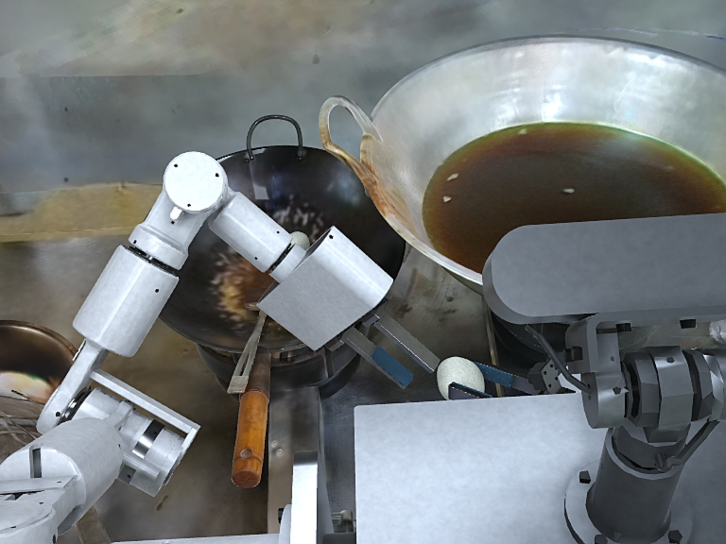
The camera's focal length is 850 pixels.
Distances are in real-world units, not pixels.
Between the point at x=597, y=12 and the point at x=237, y=117, the distance is 0.7m.
Along the optical axis, the point at x=174, y=101 is offset behind the point at x=723, y=498 by 1.2m.
The point at x=237, y=117 appears at a camera distance of 1.7m.
